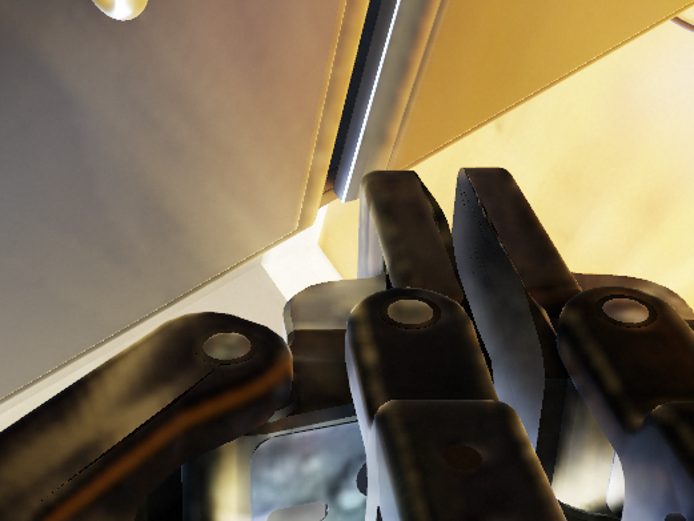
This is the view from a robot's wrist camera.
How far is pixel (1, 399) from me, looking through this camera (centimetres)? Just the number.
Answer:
43.8
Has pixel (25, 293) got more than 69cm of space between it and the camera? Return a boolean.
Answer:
False
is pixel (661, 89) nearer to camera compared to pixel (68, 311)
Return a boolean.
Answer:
False
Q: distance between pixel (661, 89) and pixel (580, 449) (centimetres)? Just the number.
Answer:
111.0
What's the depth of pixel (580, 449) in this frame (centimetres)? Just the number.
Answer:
13.1
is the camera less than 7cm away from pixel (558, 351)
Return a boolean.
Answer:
False
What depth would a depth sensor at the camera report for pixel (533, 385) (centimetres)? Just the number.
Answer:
13.3
